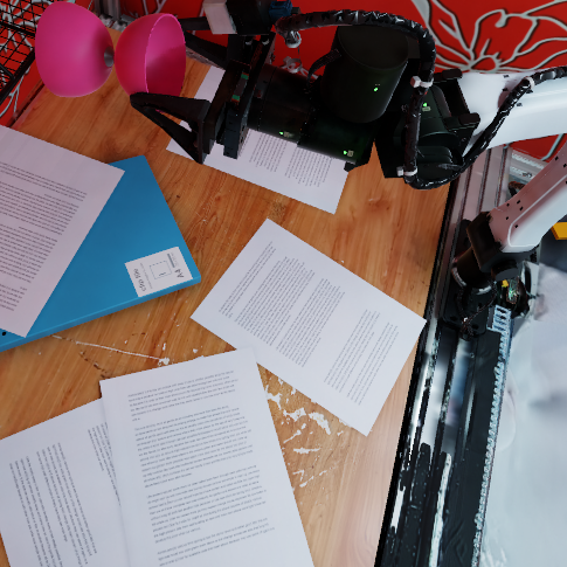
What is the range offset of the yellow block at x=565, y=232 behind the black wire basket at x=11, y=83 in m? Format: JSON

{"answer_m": 0.481}

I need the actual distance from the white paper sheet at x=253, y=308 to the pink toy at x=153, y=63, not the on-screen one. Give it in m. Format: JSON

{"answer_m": 0.398}

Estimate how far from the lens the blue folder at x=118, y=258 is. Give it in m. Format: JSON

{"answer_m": 0.802}

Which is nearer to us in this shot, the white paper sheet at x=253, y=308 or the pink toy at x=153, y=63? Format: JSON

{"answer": "pink toy"}

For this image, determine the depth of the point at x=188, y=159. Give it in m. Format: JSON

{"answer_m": 0.921}

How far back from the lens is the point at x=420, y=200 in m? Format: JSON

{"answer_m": 0.984}

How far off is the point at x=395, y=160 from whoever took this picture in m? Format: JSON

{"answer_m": 0.487}

